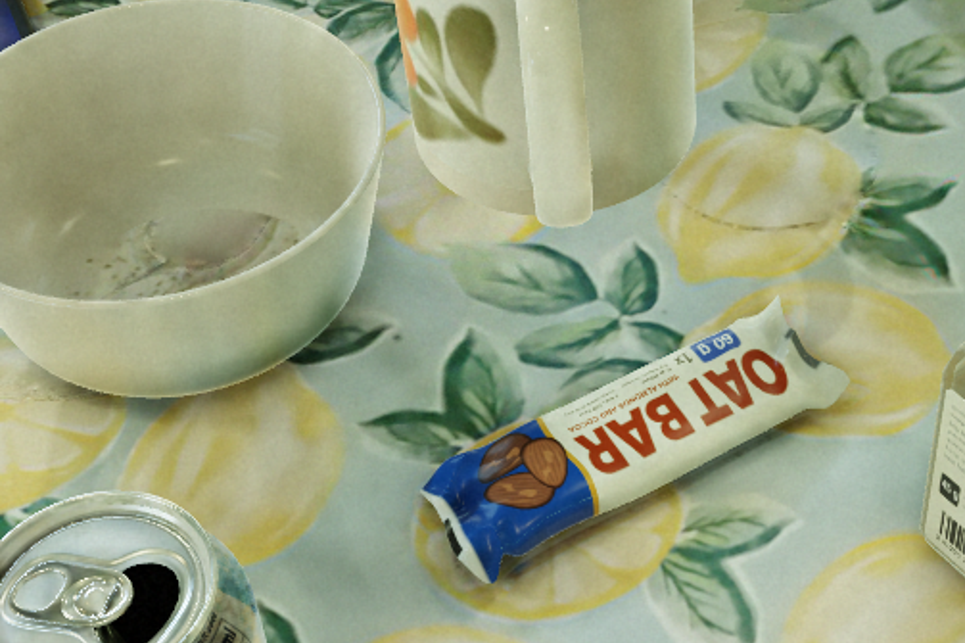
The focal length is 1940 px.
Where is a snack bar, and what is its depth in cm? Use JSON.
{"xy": [589, 432], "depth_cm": 59.9}
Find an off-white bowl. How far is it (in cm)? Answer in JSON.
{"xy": [188, 254], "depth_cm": 66.5}
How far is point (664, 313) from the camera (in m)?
0.656
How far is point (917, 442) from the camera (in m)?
0.617
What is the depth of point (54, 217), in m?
0.668
